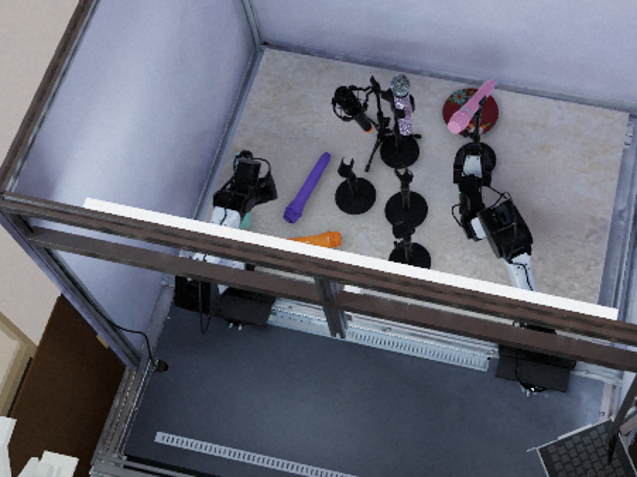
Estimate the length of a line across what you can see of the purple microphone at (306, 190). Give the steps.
Real size ≈ 22.8 cm
Edges: (286, 221), (330, 157)
Size in the image = √((330 - 286)² + (221 - 157)²) = 78 px
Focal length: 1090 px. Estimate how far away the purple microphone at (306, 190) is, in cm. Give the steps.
Depth = focal length · real size / size in the image = 1090 · 22.8 / 78 = 318.6 cm
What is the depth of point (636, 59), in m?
2.961
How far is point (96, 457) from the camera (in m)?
2.720
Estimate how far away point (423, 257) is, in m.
2.923
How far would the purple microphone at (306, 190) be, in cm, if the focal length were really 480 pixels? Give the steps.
Depth = focal length · real size / size in the image = 480 · 22.8 / 78 = 140.3 cm
